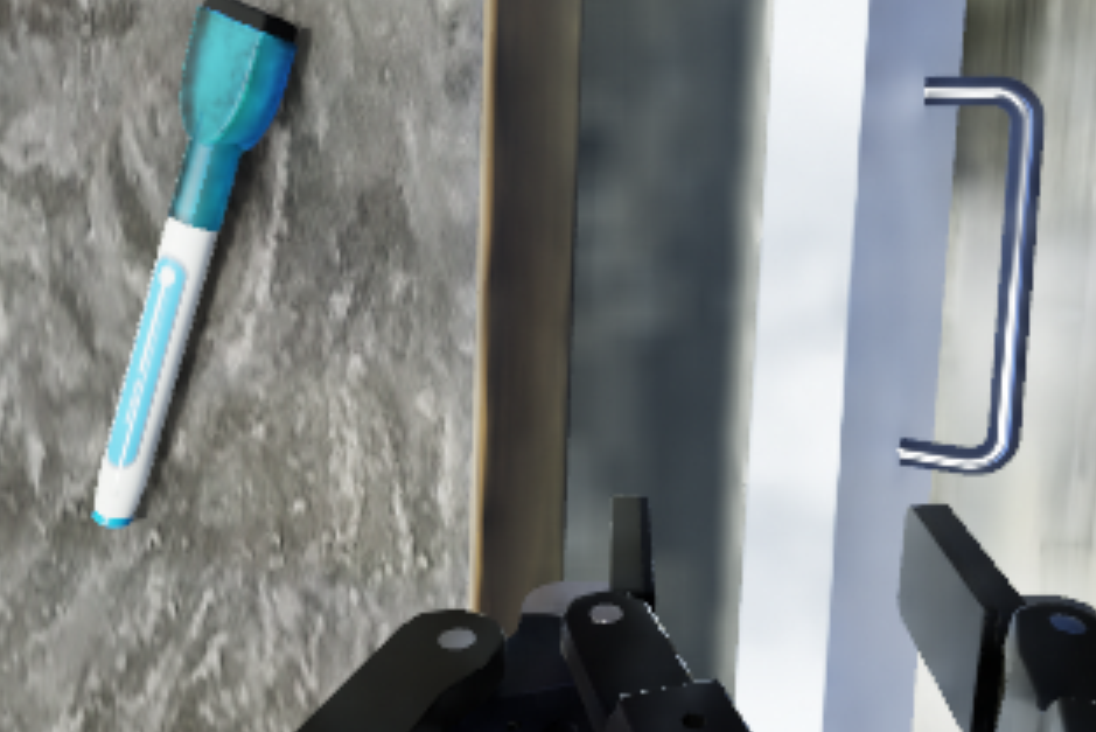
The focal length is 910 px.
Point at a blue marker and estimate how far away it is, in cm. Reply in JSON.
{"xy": [211, 162], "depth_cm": 18.6}
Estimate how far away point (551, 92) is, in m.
0.189
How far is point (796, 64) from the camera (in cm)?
18.6
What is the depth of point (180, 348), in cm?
20.0
